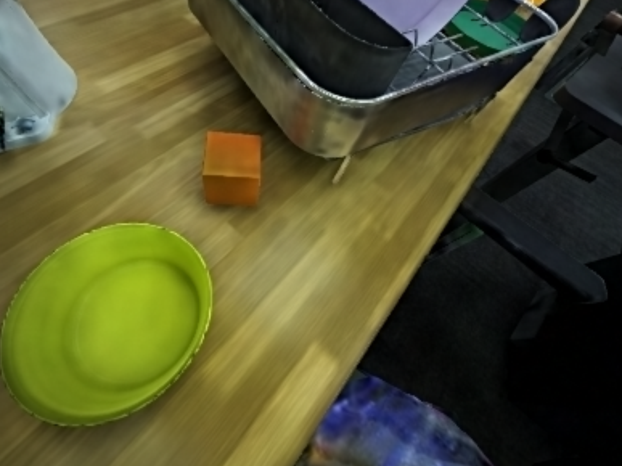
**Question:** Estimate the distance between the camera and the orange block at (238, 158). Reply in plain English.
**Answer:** The orange block at (238, 158) appears at a camera distance of 247 mm.

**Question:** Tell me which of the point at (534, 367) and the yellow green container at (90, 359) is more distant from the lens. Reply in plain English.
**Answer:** Checking the point at (534, 367) against the yellow green container at (90, 359), the farther from the camera turns out to be the point at (534, 367).

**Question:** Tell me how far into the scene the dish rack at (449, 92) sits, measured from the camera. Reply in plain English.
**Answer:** The dish rack at (449, 92) lies at roughly 287 mm from the camera.

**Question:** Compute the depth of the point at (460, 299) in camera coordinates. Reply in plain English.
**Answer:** Measured from the camera, the point at (460, 299) is 1164 mm away.

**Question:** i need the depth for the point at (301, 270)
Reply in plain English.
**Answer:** In camera coordinates, the point at (301, 270) has a depth of 274 mm.

